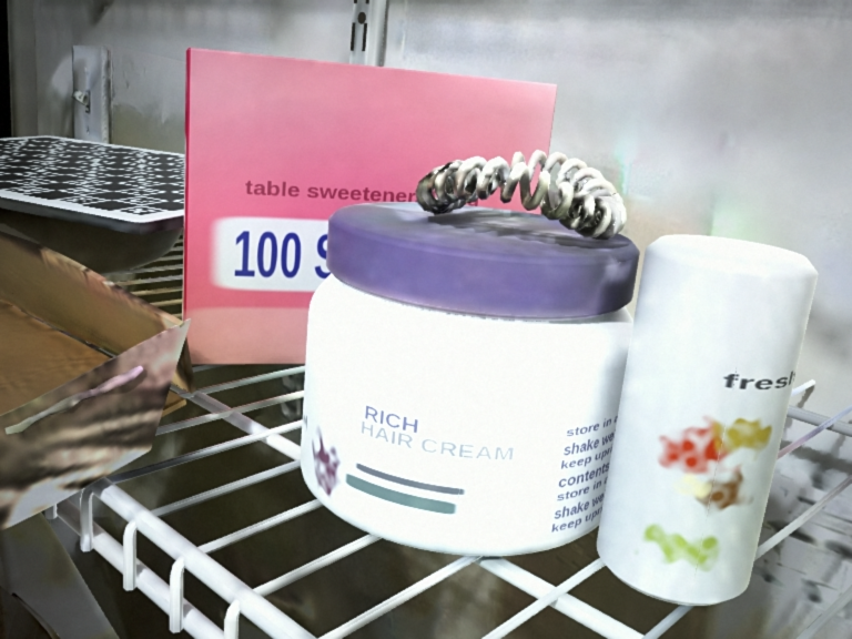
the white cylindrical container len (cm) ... 10
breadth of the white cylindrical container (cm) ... 4
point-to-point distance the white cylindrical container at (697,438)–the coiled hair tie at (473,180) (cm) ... 9
